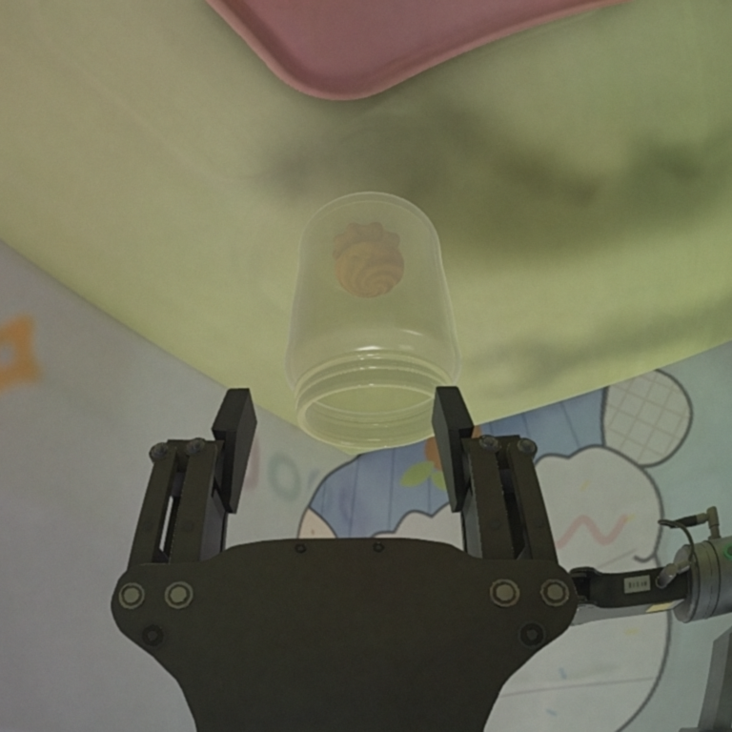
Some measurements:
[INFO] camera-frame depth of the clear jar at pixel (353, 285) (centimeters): 16.2
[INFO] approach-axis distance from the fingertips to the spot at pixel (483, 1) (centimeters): 8.6
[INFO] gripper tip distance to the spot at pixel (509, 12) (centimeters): 18.3
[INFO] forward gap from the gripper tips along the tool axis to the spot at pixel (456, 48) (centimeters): 8.7
